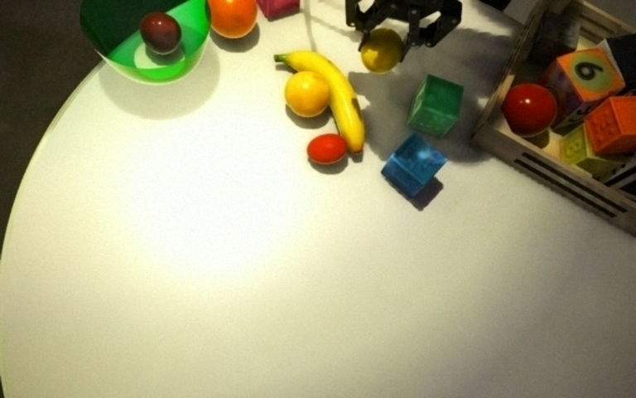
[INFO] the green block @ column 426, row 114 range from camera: 611 mm
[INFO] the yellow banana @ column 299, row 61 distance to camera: 625 mm
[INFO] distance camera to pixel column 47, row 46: 1775 mm
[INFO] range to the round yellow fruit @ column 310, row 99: 581 mm
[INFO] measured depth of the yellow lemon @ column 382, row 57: 582 mm
